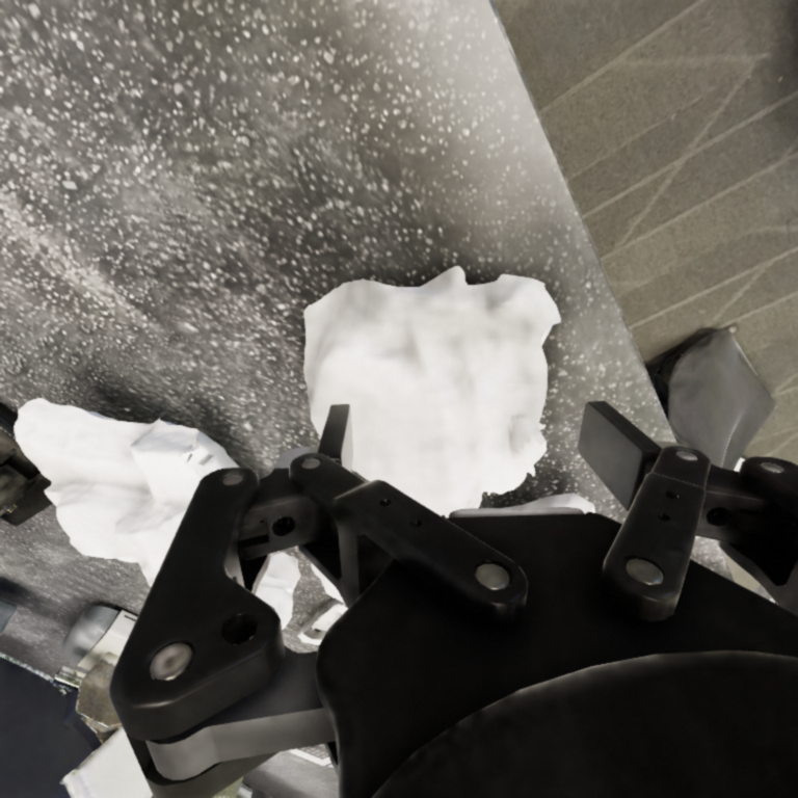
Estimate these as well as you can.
**How far does the hand need to go straight ahead to be even with the point at (631, 373) (inches)?**
1.5 inches

**How far does the hand need to go straight ahead to be even with the point at (58, 77) (inches)?**
1.9 inches

**How far does the hand need to go straight ahead to be even with the point at (53, 219) (inches)?**
2.3 inches

**Where does the point at (53, 219) sit laterally compared with the fingertips (inches)?**
Left 6.9 inches

**Camera view: the point at (58, 77) left or right of the gripper?**
Left

**Is the point at (631, 373) positioned to the left or right of the gripper in this frame?**
Right

